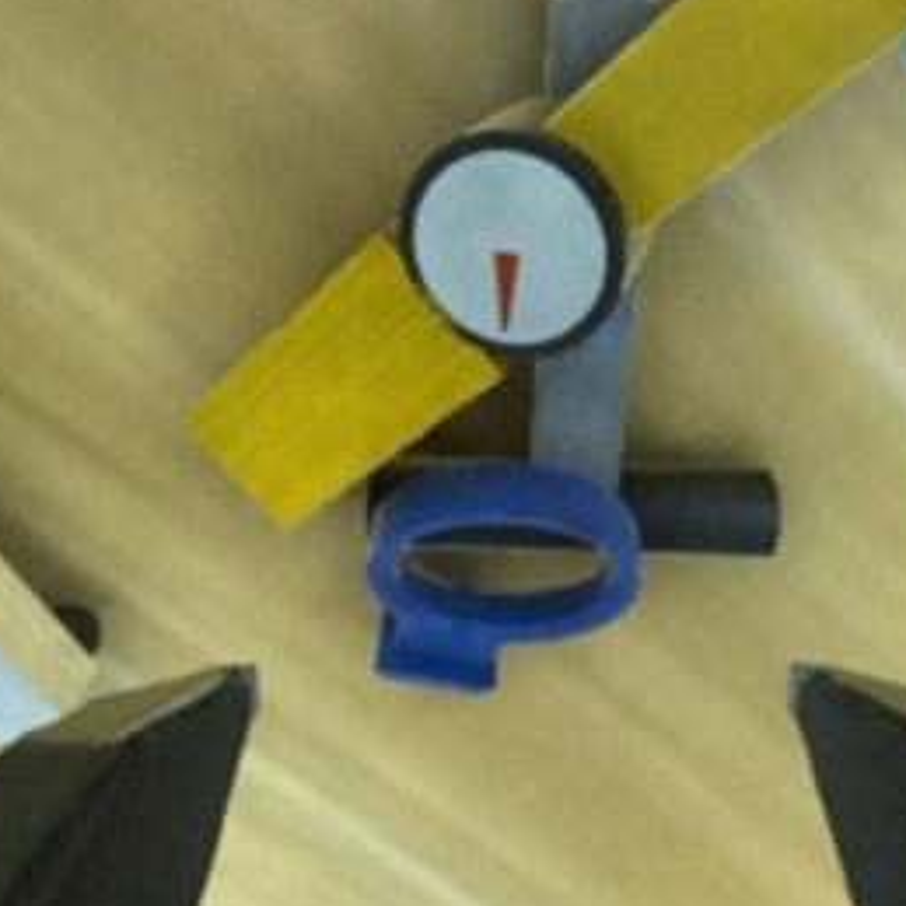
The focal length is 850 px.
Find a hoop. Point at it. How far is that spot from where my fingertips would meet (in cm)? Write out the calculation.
Where the fingertips would meet: pixel (523, 683), depth ≈ 9.0 cm
Hoop: pixel (439, 624), depth ≈ 12.8 cm
Forward = object depth − fingertip depth = 12.8 − 9.0 = 3.8 cm
Right of the fingertips ≈ -1.2 cm
Down from the fingertips ≈ 0.5 cm
Straight-line distance = √(forward² + right² + down²) = √(3.8² + (-1.2)² + 0.5²) = 4.0 cm
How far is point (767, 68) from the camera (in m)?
0.072
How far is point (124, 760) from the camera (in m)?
0.060
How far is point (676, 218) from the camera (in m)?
0.115
